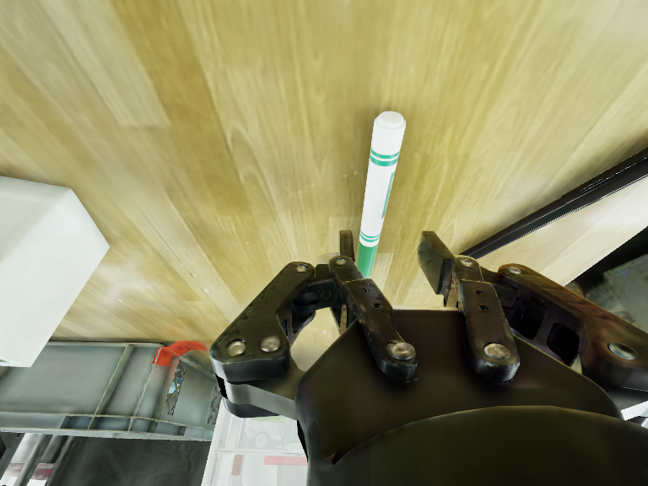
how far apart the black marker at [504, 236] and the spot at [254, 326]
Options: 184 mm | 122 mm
184 mm
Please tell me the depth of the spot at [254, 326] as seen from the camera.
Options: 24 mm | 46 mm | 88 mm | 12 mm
88 mm
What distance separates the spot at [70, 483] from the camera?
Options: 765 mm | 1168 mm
1168 mm
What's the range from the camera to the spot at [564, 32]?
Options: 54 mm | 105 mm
105 mm
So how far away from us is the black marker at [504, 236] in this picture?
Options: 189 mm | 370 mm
189 mm
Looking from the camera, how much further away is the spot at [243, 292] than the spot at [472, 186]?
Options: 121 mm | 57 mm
121 mm
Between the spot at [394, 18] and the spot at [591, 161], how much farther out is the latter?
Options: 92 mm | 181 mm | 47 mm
47 mm
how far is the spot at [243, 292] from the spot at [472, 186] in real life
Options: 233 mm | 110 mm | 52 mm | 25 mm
233 mm
